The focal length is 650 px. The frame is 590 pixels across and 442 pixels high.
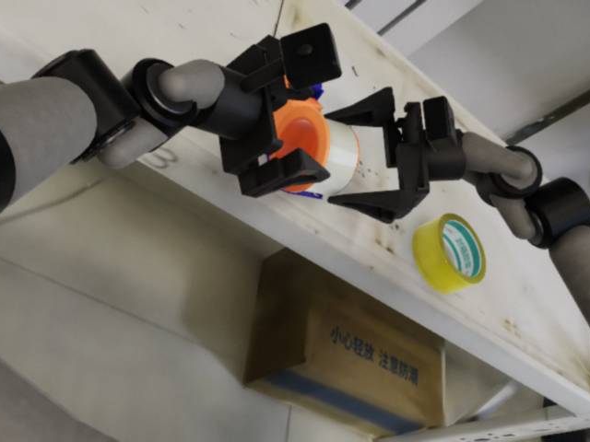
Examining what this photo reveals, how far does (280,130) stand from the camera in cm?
69.8

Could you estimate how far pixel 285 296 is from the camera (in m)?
1.203

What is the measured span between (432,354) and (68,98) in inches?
41.40

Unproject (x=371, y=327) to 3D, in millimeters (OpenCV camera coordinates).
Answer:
(140, 196, 1206)

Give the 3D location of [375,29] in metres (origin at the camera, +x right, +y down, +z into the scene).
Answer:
(0.127, -0.303, 1.034)

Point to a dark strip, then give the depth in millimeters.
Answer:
[565, 108], 1224 millimeters

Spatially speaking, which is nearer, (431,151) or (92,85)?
(92,85)

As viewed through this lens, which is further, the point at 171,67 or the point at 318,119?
the point at 318,119

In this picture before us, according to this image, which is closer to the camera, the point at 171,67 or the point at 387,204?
the point at 171,67

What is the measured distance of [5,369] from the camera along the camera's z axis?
0.201m

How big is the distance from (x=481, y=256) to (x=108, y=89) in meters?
0.570

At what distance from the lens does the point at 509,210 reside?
69.7 centimetres

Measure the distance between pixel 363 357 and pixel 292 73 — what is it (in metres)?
0.753

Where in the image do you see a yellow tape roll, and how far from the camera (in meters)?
[425, 260], 0.812 meters

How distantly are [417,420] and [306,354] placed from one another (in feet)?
0.968

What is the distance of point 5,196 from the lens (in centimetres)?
30.5

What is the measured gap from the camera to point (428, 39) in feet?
3.409

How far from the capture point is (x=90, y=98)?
0.424 meters

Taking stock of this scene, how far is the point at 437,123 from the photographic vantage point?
0.611 meters
